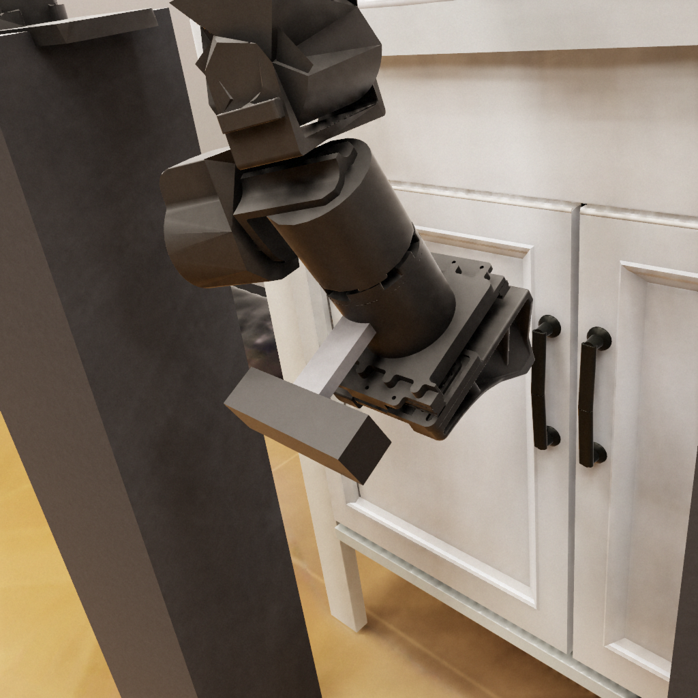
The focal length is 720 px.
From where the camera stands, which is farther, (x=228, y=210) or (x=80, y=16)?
(x=80, y=16)

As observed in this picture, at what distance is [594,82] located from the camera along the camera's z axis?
1.402 ft

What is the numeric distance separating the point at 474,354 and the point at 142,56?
284 millimetres

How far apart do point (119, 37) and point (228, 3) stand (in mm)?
189

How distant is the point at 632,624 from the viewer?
0.600 metres

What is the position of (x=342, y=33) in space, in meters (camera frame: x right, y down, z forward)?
(-0.003, -0.140, 0.321)

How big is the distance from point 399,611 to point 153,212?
27.63 inches

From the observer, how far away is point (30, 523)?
126.8 centimetres

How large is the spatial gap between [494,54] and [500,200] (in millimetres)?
95

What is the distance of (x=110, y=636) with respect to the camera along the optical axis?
0.670 m

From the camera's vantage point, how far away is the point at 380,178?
330mm

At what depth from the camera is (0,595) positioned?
44.06 inches

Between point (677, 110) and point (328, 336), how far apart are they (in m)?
0.231

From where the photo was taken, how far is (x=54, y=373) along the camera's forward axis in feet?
1.615

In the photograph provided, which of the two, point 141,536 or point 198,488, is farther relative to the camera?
point 198,488

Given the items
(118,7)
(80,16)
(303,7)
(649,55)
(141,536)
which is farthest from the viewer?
(80,16)

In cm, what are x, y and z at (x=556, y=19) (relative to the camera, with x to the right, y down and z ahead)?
(11.7, -18.6, 40.9)

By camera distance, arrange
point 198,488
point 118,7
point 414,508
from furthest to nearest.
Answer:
point 118,7, point 414,508, point 198,488

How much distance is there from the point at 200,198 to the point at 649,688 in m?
0.543

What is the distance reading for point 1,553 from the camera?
120.6 cm

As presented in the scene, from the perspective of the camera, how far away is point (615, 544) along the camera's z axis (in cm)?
56.6

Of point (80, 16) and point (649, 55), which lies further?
point (80, 16)

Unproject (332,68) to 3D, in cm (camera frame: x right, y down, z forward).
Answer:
(-0.7, -11.7, 30.3)
